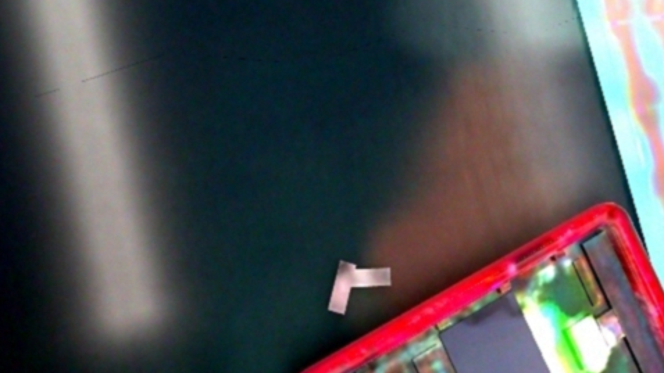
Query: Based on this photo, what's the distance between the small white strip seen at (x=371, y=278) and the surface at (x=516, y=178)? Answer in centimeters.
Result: 6.1 centimeters
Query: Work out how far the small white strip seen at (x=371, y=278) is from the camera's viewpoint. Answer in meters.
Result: 0.191 meters
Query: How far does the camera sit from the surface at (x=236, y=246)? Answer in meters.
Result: 0.181 meters
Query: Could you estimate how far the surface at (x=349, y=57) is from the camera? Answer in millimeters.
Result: 203 millimeters
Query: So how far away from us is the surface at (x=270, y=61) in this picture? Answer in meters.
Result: 0.194 meters
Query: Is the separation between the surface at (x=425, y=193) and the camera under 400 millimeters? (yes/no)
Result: yes
